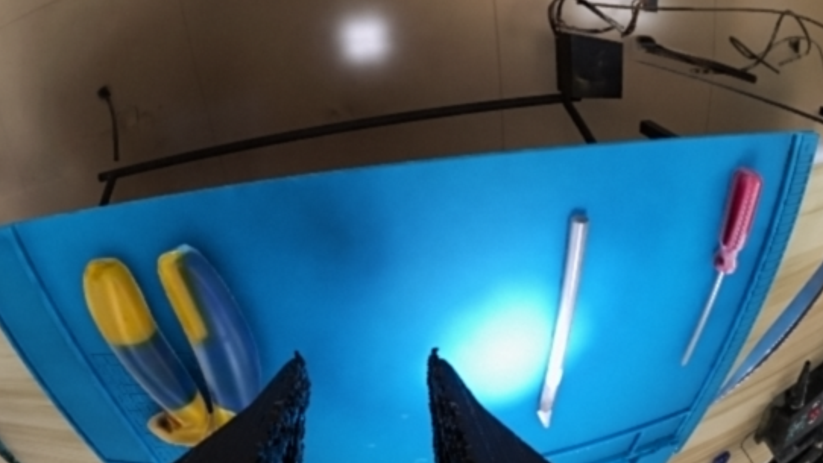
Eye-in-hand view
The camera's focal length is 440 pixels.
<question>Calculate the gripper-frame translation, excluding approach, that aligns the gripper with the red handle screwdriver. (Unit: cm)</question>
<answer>right: 17.3 centimeters / up: 2.1 centimeters</answer>
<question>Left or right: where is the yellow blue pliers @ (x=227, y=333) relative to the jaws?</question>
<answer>left</answer>
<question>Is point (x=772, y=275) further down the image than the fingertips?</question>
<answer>no</answer>
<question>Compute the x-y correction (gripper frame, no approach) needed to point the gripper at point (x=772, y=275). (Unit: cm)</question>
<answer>right: 24.7 centimeters / down: 1.5 centimeters</answer>
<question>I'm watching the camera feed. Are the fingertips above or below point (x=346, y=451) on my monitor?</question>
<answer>above</answer>
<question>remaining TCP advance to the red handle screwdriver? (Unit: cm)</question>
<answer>around 4.0 centimeters</answer>
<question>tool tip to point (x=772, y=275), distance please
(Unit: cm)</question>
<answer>around 25.3 centimeters</answer>
